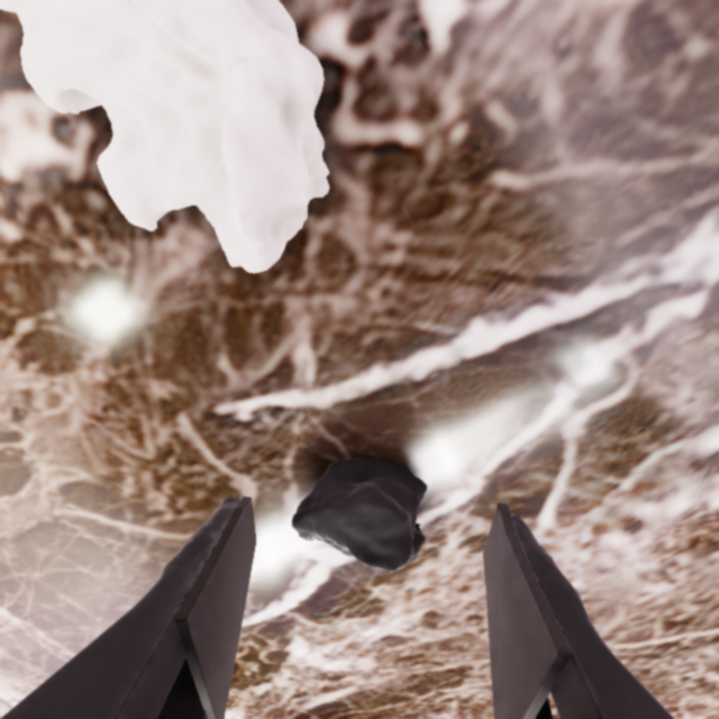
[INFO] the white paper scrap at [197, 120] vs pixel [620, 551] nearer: white paper scrap at [197, 120]
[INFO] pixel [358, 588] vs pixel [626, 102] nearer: pixel [626, 102]
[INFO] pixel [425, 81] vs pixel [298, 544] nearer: pixel [425, 81]
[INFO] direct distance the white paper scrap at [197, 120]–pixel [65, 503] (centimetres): 10
